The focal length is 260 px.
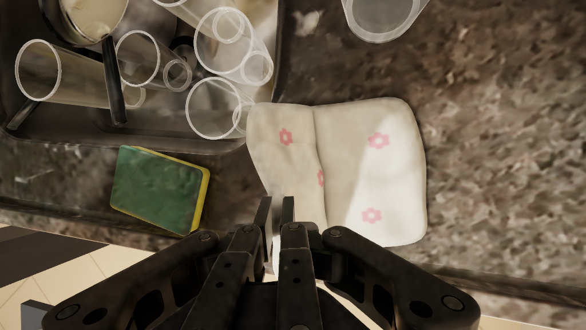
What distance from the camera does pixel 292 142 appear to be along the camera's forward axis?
0.753ft

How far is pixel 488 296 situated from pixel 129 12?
1.780ft

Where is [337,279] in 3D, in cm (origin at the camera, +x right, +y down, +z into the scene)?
(2.0, 5.0, 11.1)

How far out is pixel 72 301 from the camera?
81mm

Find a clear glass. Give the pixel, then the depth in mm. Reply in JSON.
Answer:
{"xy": [36, 75], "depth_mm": 377}

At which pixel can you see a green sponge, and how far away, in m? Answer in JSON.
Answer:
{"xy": [135, 192], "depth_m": 0.296}

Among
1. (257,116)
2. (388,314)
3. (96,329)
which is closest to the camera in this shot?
(96,329)

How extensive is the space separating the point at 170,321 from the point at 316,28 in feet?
0.880

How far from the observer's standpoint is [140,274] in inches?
3.59

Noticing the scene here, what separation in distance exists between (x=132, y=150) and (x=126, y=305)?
257mm

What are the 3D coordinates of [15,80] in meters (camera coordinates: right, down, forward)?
(-0.445, -0.135, 0.410)

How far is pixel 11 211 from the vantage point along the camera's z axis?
35.5cm

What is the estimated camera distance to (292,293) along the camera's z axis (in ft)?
0.242

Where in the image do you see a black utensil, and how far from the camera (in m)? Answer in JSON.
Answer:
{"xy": [24, 110], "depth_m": 0.390}

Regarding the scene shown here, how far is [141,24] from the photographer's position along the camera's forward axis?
39.0 cm

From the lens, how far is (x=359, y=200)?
252 mm

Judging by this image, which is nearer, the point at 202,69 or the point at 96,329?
the point at 96,329

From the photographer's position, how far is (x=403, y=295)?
0.077 meters

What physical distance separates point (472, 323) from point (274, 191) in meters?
0.113

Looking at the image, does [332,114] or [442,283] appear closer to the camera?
[442,283]
